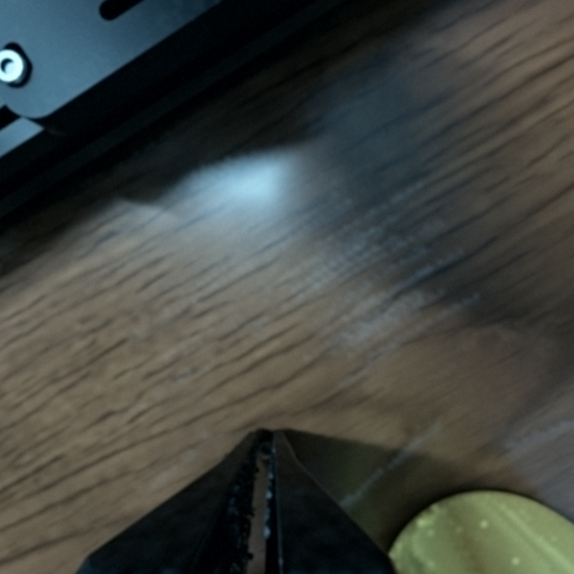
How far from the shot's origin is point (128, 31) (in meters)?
0.063

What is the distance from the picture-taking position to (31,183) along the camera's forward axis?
0.090m

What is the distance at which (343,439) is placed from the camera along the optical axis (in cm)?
12.2

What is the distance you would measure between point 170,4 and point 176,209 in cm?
6.7

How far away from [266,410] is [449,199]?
13.1 cm

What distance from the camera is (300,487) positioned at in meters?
0.066

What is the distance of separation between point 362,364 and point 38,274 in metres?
0.158

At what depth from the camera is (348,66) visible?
0.104m

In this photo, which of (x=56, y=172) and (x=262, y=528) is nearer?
(x=56, y=172)

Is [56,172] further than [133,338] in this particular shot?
No

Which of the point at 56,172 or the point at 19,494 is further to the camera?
the point at 19,494

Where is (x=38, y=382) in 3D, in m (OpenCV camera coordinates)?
(-0.119, 0.044, 0.116)

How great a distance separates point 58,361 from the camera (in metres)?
0.115

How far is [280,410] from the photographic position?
4.72 inches

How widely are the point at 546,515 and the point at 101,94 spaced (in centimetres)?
22.6

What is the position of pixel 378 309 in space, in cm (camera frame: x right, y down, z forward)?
(4.3, 1.0, 11.6)

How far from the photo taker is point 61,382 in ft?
0.382

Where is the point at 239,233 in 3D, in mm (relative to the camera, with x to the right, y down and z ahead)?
(-23, -26, 111)

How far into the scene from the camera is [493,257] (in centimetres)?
11.4

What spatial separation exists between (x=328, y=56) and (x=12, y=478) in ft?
0.818

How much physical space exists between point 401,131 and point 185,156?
0.330 ft
